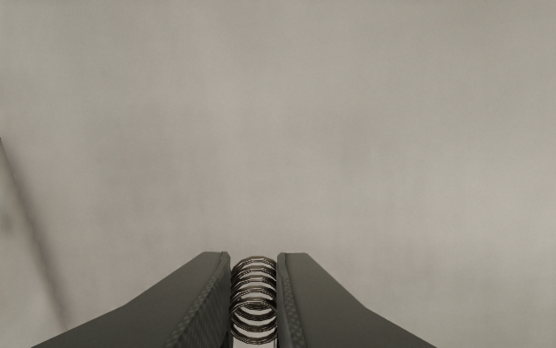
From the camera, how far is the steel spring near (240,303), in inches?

Roughly 3.5 in.

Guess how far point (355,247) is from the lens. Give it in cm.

That's 13.1 cm.

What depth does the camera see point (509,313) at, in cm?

13.9 cm from the camera.

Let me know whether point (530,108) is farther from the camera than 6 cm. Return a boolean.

True

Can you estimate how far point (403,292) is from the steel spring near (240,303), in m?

0.060 m or so.

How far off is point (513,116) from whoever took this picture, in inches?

4.7 in.

